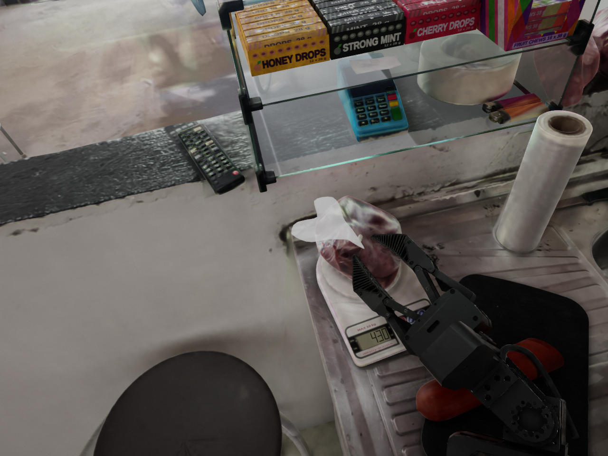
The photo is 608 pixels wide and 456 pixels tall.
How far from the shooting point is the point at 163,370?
0.853 meters

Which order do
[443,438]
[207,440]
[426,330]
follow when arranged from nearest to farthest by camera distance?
1. [426,330]
2. [443,438]
3. [207,440]

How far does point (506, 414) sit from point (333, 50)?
0.451 m

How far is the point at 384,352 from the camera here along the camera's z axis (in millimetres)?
574

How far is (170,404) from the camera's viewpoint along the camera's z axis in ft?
2.640

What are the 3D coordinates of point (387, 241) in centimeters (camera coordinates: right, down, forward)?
(10.3, 1.6, 53.2)

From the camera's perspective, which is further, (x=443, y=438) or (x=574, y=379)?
(x=574, y=379)

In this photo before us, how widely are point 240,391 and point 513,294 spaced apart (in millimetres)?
502

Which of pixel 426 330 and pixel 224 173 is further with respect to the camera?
pixel 224 173

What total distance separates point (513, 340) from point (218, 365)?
20.94 inches

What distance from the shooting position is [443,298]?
45.9cm

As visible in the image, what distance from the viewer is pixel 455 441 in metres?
0.399

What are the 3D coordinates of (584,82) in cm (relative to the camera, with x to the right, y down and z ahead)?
(41.3, -21.3, 63.9)

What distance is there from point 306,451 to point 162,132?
0.910 m

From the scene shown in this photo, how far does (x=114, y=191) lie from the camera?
2.054ft

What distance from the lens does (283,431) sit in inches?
47.42

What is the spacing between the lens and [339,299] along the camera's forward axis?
625 mm

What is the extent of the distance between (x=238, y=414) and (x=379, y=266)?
41.1 cm

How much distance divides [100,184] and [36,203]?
0.092 metres

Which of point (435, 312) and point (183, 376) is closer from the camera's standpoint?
point (435, 312)

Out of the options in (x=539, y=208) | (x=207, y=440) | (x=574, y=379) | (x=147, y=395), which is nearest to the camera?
(x=574, y=379)

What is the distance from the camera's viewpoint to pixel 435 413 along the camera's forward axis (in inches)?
19.51

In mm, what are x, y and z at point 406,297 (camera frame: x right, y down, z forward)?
(146, 99, 619)
